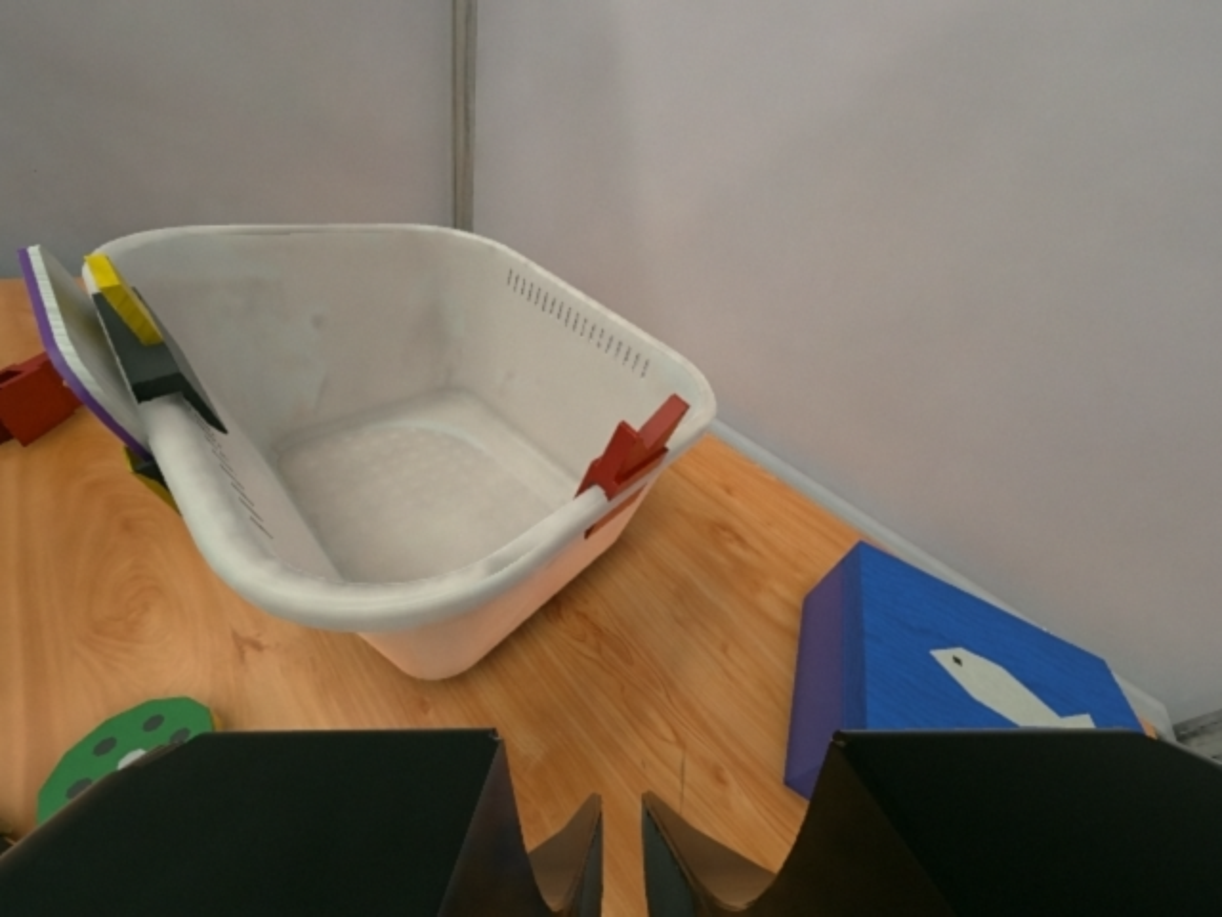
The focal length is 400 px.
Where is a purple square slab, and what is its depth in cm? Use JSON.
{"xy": [98, 390], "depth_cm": 13.0}
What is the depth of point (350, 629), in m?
0.12
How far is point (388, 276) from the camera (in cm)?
37.2
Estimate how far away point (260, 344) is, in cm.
31.7
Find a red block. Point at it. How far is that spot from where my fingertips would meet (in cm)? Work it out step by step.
Where the fingertips would meet: pixel (621, 794), depth ≈ 10.4 cm
Red block: pixel (631, 446), depth ≈ 15.9 cm
Ahead = object depth − fingertip depth = 15.9 − 10.4 = 5.5 cm
Right of the fingertips ≈ 0.5 cm
Down from the fingertips ≈ -9.3 cm
Total distance = √(ahead² + right² + down²) = √(5.5² + 0.5² + (-9.3)²) = 10.8 cm
